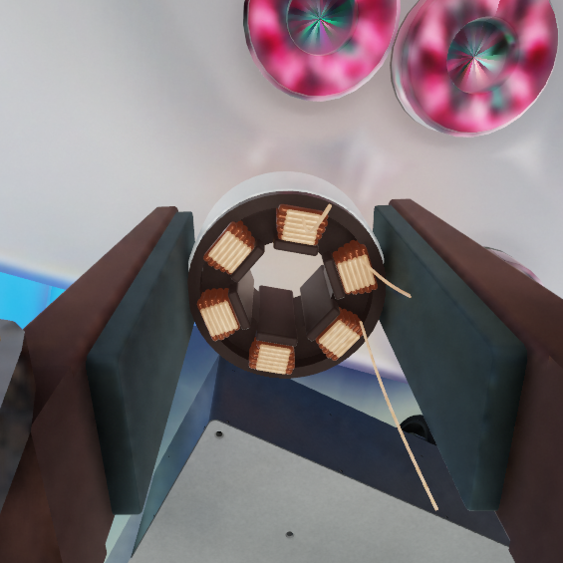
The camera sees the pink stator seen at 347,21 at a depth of 4.9 inches.
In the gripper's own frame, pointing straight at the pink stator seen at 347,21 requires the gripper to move up.
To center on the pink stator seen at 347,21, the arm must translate right.
